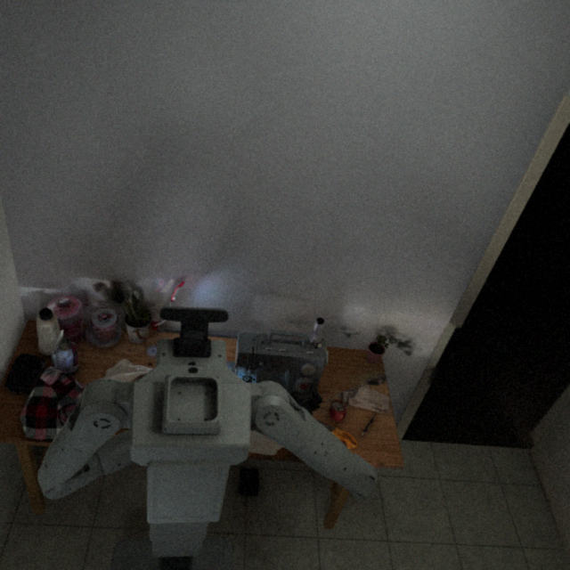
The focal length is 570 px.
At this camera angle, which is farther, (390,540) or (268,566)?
(390,540)

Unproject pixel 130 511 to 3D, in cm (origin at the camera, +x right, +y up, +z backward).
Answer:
(-74.8, -109.7, -275.7)

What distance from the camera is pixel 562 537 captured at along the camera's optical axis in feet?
9.848

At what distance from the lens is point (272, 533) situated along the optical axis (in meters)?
2.791

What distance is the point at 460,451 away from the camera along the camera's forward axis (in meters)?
3.336

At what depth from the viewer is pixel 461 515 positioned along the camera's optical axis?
3035 millimetres

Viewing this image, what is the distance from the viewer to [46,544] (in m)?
2.583

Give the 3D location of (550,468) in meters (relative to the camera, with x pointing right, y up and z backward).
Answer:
(1.474, -1.015, -3.159)

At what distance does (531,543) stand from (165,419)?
2574 mm

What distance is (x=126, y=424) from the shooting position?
1502 mm

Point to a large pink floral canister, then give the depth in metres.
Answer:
(68,305), 2.393 metres

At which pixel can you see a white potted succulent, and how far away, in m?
(143,319), 2.478 m

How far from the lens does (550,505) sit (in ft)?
10.253

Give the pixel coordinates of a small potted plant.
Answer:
(374, 349)

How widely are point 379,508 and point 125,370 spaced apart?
5.064 ft

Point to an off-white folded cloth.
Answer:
(382, 404)

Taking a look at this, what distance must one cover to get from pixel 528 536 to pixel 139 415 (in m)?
2.590

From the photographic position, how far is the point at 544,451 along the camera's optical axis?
3.231m

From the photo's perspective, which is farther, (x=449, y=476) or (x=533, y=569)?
(x=449, y=476)

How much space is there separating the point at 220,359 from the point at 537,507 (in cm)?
248.7
